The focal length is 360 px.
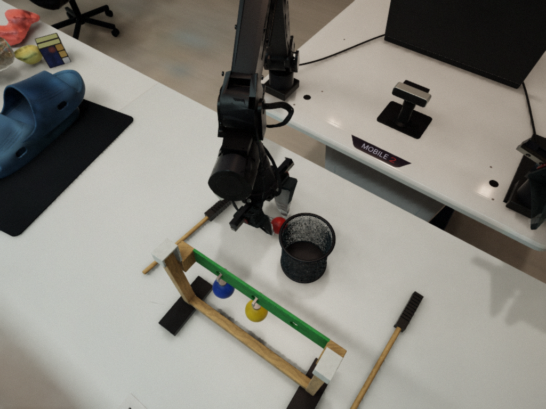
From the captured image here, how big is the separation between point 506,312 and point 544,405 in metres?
0.14

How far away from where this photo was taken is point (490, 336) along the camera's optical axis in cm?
58.2

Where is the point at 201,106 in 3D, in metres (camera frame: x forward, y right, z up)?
(0.892, -0.179, 0.245)

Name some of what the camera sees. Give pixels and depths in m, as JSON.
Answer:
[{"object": "trestle", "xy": [185, 310], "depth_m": 0.594}, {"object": "black basket", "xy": [298, 256], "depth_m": 0.660}, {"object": "blue slipper", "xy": [51, 98], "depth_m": 0.771}, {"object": "black mat", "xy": [73, 152], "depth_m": 0.803}, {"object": "multicoloured block", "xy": [52, 52], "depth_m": 0.953}, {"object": "pole", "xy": [209, 215], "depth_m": 0.693}]

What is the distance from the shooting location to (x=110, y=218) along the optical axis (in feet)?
2.33

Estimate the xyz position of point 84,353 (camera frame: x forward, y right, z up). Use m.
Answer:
(0.569, -0.300, -0.237)

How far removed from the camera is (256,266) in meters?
0.65

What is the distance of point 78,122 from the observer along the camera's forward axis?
0.86m

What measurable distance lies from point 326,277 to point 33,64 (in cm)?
98.5

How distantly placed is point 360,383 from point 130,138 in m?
0.69

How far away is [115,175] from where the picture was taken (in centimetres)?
77.1

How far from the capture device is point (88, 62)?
3.264 feet

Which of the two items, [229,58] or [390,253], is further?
[229,58]

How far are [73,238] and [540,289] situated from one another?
85.7 centimetres

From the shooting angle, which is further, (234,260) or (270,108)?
(234,260)

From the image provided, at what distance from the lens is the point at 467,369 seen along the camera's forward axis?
554 millimetres

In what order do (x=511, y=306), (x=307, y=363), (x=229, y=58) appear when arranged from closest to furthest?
(x=307, y=363), (x=511, y=306), (x=229, y=58)

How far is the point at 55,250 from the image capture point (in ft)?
2.20
